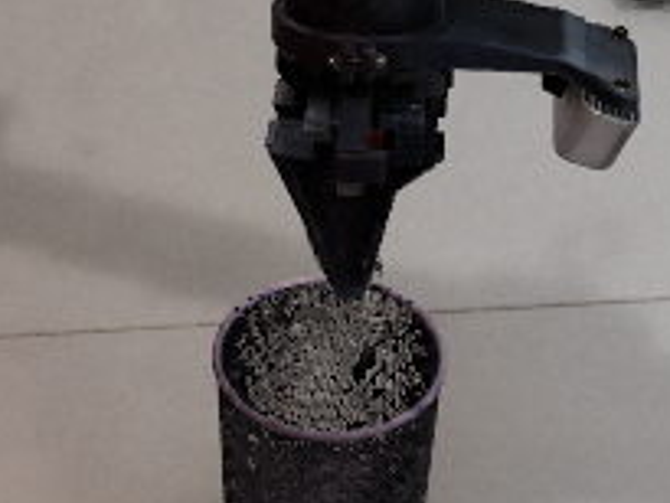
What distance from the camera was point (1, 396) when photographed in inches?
52.78

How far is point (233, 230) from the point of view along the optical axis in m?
1.423

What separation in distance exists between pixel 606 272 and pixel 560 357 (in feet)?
0.195

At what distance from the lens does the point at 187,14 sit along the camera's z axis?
153.8 centimetres

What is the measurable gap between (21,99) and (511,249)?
245mm

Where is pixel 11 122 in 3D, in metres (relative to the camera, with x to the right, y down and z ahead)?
(-0.149, -0.059, 1.474)

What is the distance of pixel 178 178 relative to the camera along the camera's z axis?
57.01 inches

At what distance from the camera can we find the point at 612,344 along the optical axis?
1.374 metres

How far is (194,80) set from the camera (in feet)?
4.924

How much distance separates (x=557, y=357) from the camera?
53.82 inches

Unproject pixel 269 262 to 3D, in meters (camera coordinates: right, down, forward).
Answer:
(-0.029, 0.005, 1.407)

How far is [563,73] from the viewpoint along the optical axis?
3.632 feet

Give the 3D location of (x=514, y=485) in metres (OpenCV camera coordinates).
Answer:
(0.074, 0.096, 1.310)

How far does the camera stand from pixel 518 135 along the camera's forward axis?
1477mm
